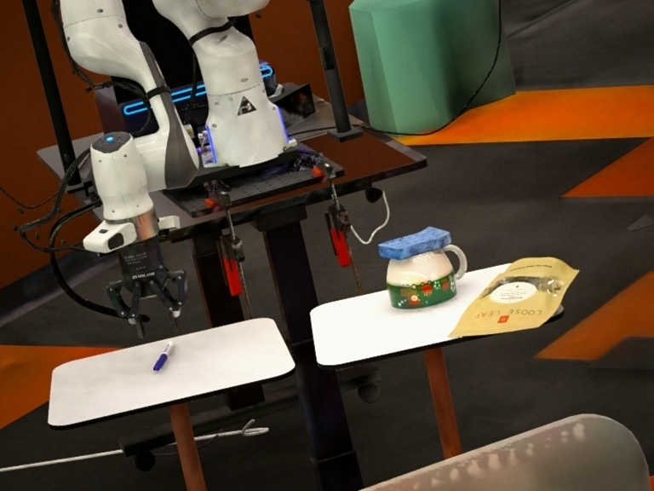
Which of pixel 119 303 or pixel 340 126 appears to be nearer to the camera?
pixel 119 303

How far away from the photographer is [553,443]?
10.331 ft

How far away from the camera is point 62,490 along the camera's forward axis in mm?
5710

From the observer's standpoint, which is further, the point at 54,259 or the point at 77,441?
the point at 77,441

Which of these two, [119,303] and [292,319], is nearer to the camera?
[119,303]

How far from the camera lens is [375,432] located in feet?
18.571

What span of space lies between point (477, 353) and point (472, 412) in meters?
0.407

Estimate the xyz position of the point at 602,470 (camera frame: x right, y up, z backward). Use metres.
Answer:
(0.346, -0.282, -3.156)

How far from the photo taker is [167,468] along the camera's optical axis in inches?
224.86

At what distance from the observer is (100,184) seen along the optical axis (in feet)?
13.949

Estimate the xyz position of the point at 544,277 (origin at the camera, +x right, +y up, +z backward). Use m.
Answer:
(0.366, -0.054, -4.226)

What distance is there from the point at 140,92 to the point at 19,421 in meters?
2.068

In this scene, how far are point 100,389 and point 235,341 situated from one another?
0.262 m

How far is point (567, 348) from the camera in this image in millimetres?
5951

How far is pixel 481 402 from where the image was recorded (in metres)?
5.709

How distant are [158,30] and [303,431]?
1080 mm

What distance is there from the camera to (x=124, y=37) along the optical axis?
4.346 meters
